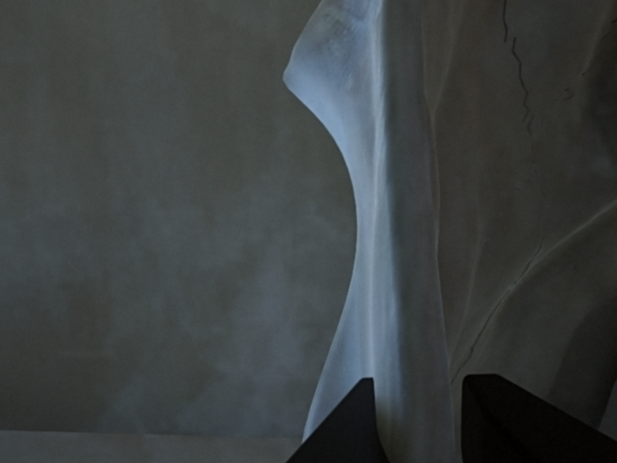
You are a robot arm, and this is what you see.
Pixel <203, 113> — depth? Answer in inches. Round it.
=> 18 in or so.
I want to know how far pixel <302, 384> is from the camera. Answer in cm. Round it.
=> Roughly 55 cm from the viewpoint.
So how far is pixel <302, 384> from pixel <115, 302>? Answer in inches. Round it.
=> It comes to 5 in.
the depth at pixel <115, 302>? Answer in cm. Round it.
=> It's about 50 cm away.
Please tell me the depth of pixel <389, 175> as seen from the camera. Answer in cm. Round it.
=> I'd estimate 8 cm.
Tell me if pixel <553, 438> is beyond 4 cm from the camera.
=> Yep.
